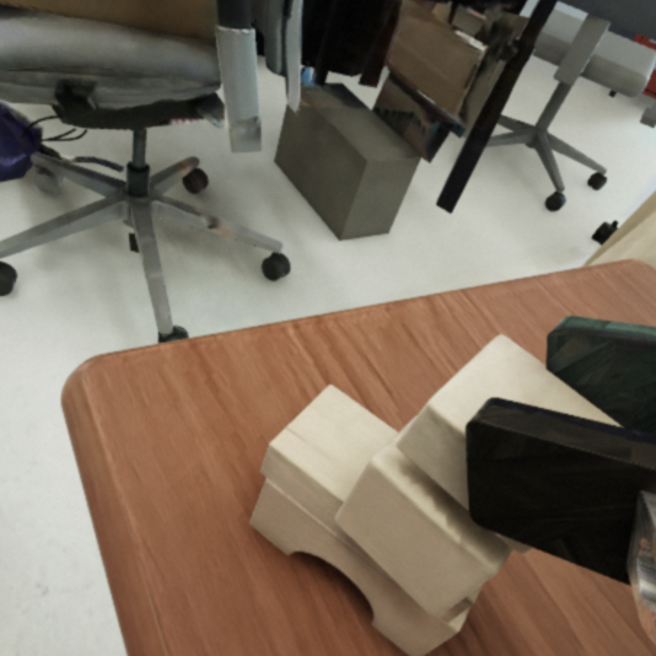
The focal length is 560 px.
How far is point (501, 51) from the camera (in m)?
1.026
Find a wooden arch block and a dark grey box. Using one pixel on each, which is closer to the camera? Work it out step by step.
Wooden arch block: at (410, 627), depth ≈ 14.8 cm
Dark grey box: at (376, 163), depth ≈ 143.2 cm
Comparison: 14.8 < 143.2
Answer: wooden arch block
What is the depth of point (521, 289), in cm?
29.3
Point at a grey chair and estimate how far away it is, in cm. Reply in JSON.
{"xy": [89, 90], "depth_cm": 79.1}
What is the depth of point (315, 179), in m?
1.627
